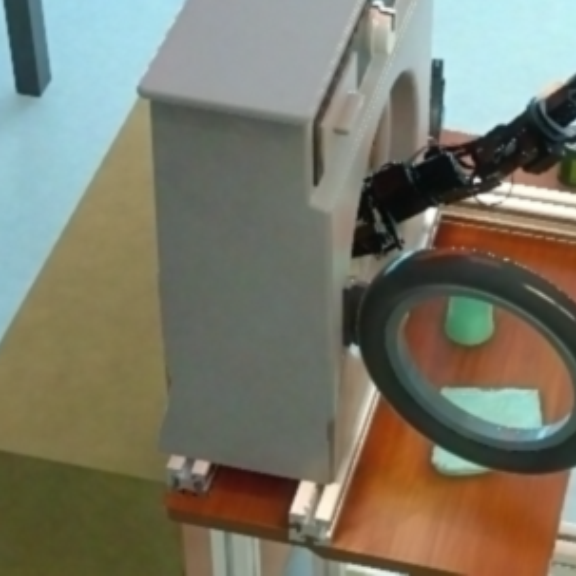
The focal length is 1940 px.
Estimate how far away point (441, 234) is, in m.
2.119
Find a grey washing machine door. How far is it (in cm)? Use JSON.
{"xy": [487, 364], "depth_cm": 168.2}
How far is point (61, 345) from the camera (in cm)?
216.1
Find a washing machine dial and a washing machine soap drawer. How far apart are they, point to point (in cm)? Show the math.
Washing machine dial: at (379, 31), depth ≈ 166.6 cm
Washing machine soap drawer: at (341, 107), depth ≈ 159.4 cm
Difference across the image ≈ 7.1 cm
Depth difference = 166.6 − 159.4 = 7.2 cm
Straight-line distance = √(difference across the image² + depth difference²) = √(7.1² + 7.2²) = 10.1 cm
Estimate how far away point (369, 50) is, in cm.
167.0
